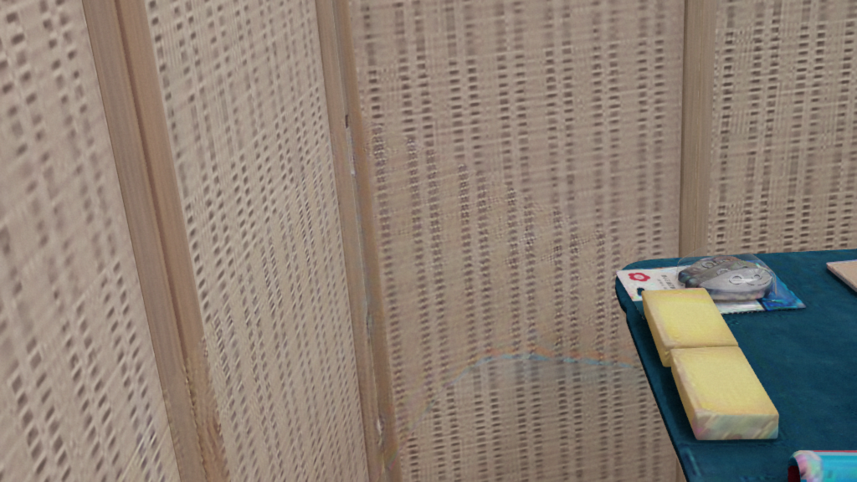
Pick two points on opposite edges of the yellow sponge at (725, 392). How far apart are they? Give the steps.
Actual size ≈ 7.3 cm
Opposite edges: (679, 395), (765, 391)
Apparent size = √((765 - 679)² + (395 - 391)²) = 86 px
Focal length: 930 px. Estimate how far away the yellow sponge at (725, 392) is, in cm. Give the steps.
Depth = focal length · actual size / apparent size = 930 · 7.3 / 86 = 78.9 cm
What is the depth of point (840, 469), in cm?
67.4
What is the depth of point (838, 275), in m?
1.041
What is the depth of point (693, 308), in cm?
94.2
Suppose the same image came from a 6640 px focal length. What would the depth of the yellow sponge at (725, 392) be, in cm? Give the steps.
Depth = focal length · actual size / apparent size = 6640 · 7.3 / 86 = 563.6 cm
